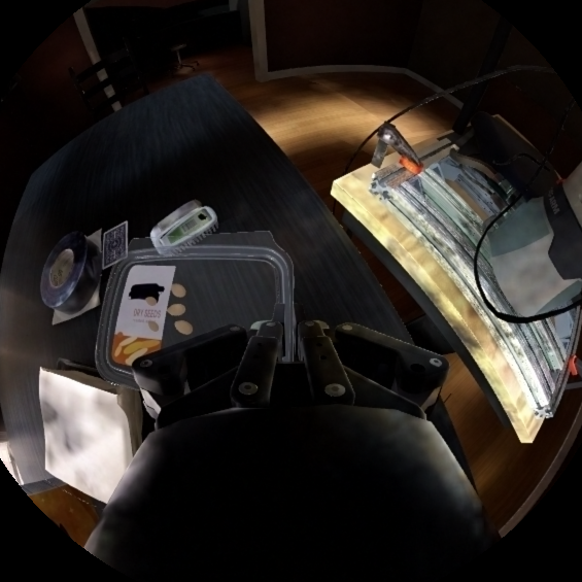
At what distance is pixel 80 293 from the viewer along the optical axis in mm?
280

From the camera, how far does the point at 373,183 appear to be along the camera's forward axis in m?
0.313

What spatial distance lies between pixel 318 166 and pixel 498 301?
1432 mm

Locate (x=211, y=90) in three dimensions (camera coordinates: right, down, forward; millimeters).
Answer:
(-268, -677, 549)

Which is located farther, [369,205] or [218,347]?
[369,205]

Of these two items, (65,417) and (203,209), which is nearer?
(65,417)

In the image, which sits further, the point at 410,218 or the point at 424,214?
the point at 410,218

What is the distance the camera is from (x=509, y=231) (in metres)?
0.198

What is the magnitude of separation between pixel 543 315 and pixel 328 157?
1.628 meters

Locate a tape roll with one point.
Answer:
(87, 266)

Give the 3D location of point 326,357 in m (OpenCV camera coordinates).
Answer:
(0.012, 0.024, 0.080)

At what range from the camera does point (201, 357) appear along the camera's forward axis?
9.4 cm

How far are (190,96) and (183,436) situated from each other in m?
0.911

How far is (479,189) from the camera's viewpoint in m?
0.307

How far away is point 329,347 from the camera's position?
0.282 feet

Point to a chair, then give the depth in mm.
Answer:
(133, 88), 782 mm

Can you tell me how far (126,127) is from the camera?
499mm

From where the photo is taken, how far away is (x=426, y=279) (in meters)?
0.285

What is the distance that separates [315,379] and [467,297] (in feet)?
1.032
